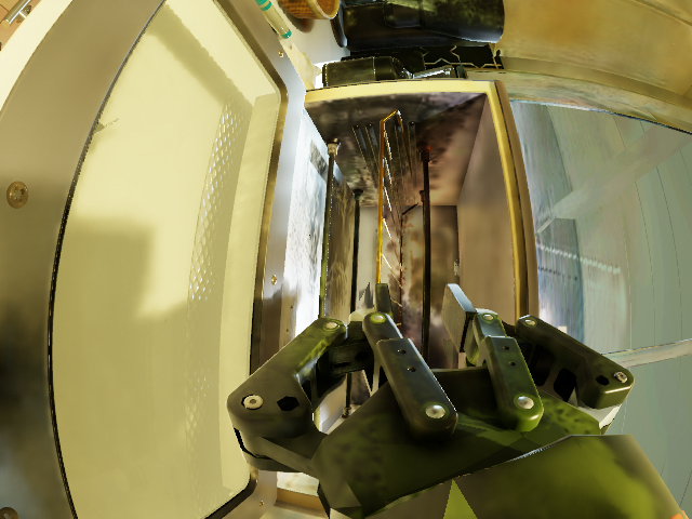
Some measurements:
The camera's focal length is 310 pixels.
Vertical misalignment, gripper frame, to the point at (493, 127): how much and which way, in centimeters?

Looks like 10.8 centimeters up.

Vertical misalignment, gripper frame, to the point at (433, 349): how much and which way, in centimeters?

Looks like 19.9 centimeters down.

how far do the fingers have to go forward to get to the point at (433, 349)
Use centimeters.

I'd say 23.4 centimeters.

How far is the point at (477, 255) from the end of the gripper fingers, in centimeters?

The point at (477, 255) is 18.2 centimeters away.

Still short of the point at (493, 127) after the jaws advance 6 centimeters straight ahead? (yes/no)

Yes

Which way is the point at (493, 127), left or right of the gripper jaws?

Right, judging by the image.

